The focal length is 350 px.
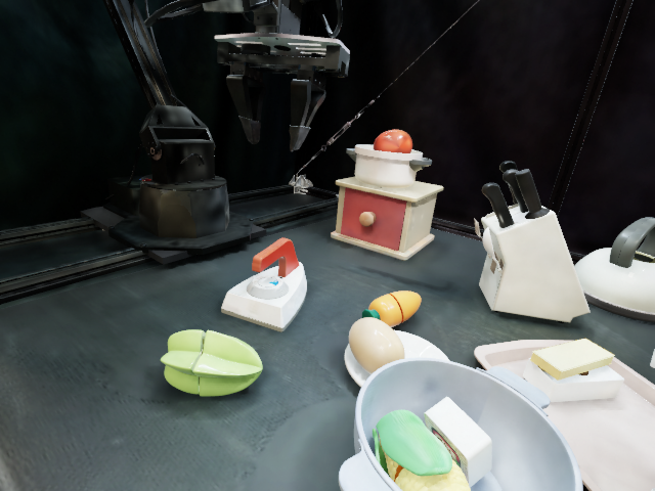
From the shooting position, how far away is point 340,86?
83.1 cm

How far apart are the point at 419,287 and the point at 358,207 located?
0.184m

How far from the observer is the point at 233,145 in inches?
29.91

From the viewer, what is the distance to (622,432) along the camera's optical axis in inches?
10.83

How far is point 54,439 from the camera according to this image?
0.228 meters

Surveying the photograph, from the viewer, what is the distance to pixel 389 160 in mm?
550

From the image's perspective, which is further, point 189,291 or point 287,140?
point 287,140

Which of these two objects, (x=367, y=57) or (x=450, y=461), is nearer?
(x=450, y=461)

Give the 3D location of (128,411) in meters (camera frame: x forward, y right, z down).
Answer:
(0.253, -0.145, 0.121)

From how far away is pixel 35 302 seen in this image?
36.8 cm

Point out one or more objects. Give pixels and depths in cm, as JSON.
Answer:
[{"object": "carrot", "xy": [390, 304], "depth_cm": 36.8}, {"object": "white pot", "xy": [396, 165], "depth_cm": 55.3}, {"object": "knife block", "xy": [533, 276], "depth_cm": 40.8}, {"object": "wooden box", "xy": [411, 217], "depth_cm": 56.0}, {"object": "green fruit", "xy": [216, 366], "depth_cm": 25.8}]

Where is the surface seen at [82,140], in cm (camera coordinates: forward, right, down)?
(56.2, -39.6, -17.0)

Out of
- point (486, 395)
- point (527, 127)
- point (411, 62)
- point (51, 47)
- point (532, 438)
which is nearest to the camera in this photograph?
point (532, 438)

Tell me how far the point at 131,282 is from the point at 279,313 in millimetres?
203

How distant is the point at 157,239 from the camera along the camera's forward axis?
19.46 inches

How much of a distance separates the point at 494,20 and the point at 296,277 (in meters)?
0.589

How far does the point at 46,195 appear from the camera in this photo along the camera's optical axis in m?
0.533

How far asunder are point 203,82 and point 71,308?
1.654ft
